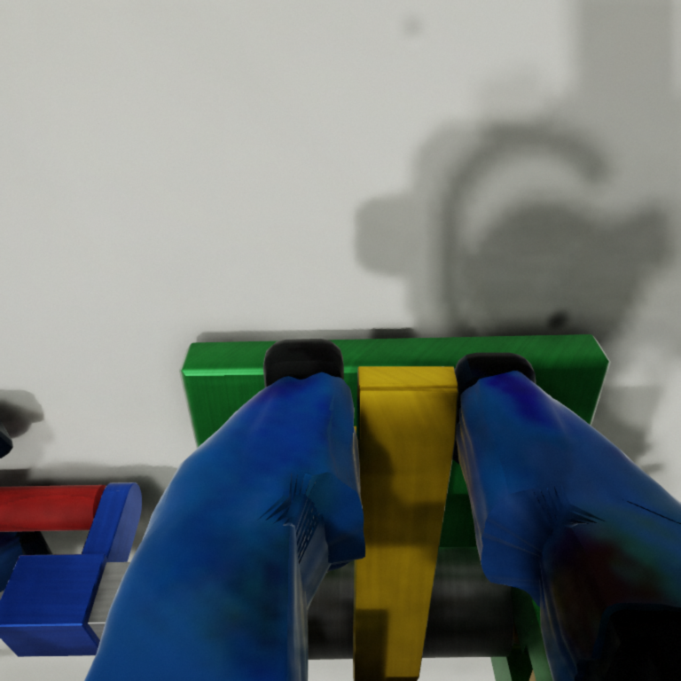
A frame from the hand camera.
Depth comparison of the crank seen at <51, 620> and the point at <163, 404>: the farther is the point at <163, 404>.
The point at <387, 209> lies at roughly 12.3 cm from the camera.
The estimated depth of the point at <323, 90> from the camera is 10.9 cm.
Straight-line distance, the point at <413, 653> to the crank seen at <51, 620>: 8.0 cm.
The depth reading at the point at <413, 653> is 11.0 cm.
